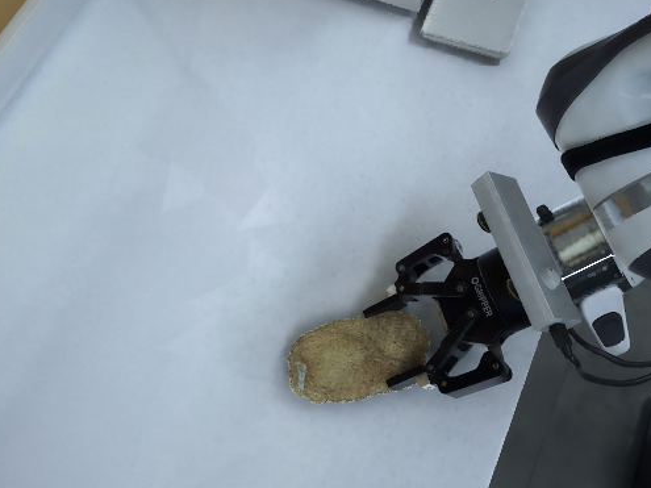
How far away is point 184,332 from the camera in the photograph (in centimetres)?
87.2

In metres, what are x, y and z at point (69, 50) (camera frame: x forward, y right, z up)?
(1.036, -0.282, 0.213)

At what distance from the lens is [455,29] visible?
1.018m

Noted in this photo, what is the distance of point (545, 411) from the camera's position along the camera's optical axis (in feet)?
5.644

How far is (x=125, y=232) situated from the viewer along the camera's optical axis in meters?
0.924

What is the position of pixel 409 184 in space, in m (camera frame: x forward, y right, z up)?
(0.949, 0.086, 0.060)

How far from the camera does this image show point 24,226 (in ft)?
3.044

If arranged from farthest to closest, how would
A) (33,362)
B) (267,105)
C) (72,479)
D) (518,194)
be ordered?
(267,105) → (33,362) → (72,479) → (518,194)

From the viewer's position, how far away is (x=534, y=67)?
40.22 inches

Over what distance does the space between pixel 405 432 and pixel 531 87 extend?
412 mm

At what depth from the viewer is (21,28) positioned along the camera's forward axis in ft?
3.245

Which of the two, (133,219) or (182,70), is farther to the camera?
(182,70)

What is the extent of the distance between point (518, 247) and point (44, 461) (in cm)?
44.6

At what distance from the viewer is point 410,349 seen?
0.834 metres

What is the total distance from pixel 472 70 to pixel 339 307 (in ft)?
1.050

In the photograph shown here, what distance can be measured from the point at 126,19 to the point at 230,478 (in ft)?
1.767

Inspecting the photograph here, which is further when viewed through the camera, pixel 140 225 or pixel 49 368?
pixel 140 225
